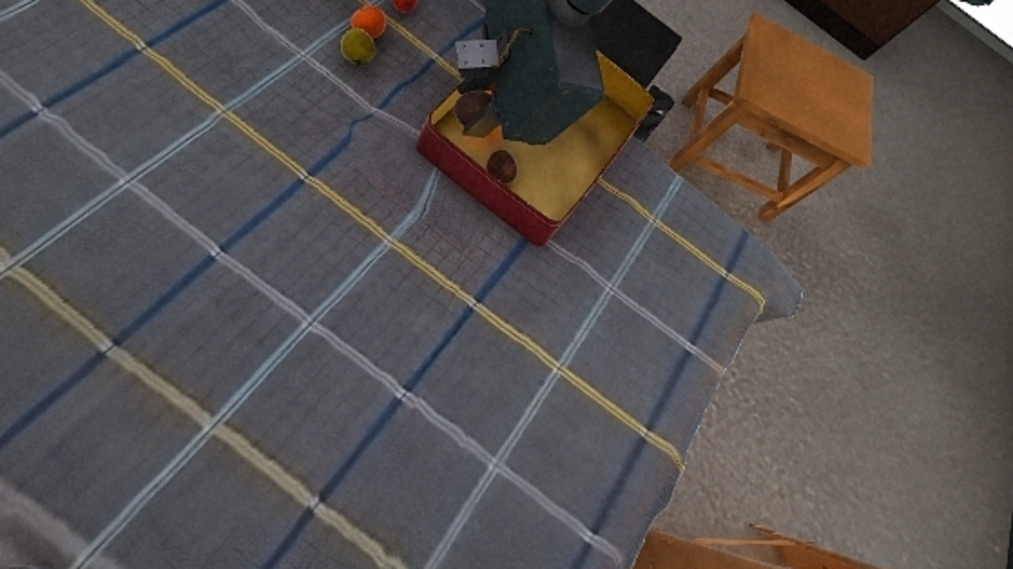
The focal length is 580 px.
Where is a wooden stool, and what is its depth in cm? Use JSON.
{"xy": [798, 86], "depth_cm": 133.7}
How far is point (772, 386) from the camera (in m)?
1.366
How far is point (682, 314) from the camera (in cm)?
64.3
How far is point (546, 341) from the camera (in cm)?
57.9
